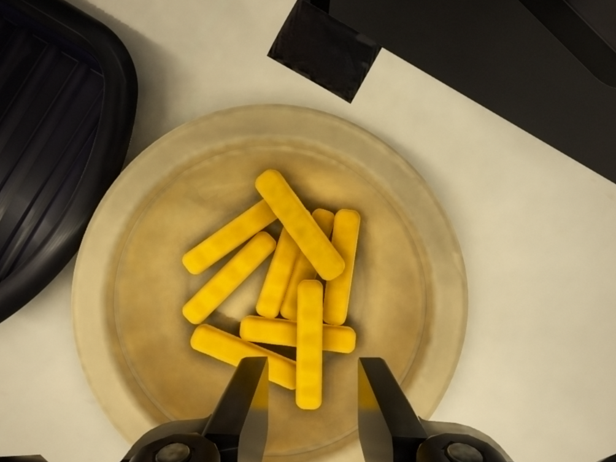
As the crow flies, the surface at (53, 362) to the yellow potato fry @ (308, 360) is 134 millimeters.
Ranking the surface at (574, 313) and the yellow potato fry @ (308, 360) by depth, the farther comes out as the surface at (574, 313).
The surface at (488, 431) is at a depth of 169 millimeters.
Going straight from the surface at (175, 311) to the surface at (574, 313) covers 202 millimeters.
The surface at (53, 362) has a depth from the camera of 168 millimeters.
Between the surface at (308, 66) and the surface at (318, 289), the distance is 113 millimeters.
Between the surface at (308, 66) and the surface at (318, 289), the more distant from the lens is the surface at (308, 66).
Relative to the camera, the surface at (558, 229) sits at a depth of 170 millimeters.
